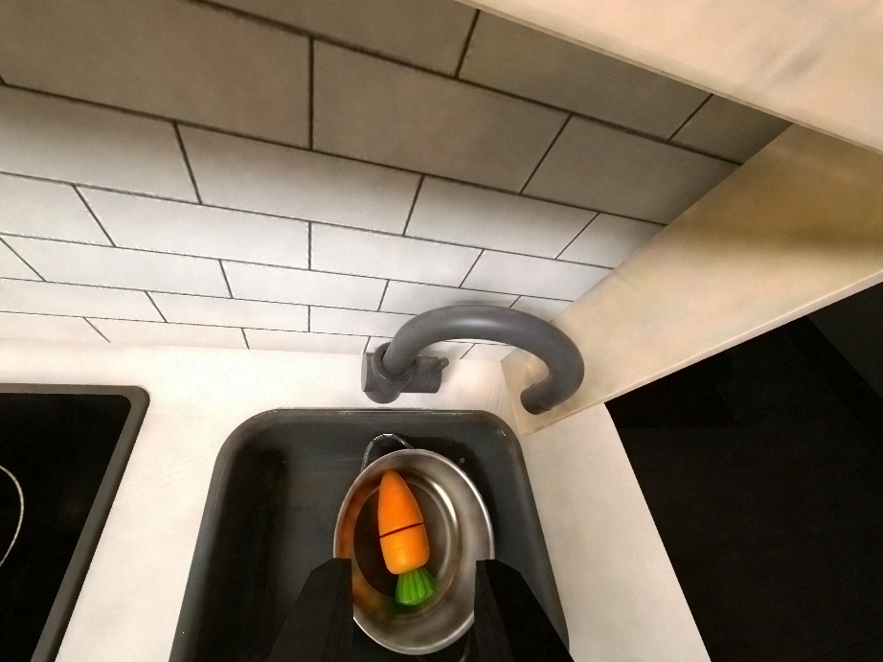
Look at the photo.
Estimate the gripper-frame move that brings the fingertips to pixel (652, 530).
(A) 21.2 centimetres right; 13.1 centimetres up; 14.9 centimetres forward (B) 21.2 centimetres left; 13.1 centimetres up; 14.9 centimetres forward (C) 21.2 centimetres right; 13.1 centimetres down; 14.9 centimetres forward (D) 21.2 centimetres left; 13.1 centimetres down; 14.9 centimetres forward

(C)

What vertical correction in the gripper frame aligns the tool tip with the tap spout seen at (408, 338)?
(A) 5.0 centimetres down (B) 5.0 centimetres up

(B)

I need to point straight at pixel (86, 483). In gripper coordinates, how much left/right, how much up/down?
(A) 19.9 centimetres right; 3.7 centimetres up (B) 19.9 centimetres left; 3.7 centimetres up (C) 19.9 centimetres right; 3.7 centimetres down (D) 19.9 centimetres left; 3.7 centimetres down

(D)

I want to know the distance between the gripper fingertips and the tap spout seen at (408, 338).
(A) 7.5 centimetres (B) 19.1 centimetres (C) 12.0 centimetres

(C)

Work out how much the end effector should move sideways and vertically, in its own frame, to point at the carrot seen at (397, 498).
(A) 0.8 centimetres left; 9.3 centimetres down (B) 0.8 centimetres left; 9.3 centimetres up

(A)

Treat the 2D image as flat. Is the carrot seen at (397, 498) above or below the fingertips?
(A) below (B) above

(B)

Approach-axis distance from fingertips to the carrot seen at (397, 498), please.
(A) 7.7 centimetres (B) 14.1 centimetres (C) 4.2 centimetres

(B)

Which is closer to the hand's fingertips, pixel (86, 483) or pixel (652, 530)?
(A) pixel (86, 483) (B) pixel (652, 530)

(A)

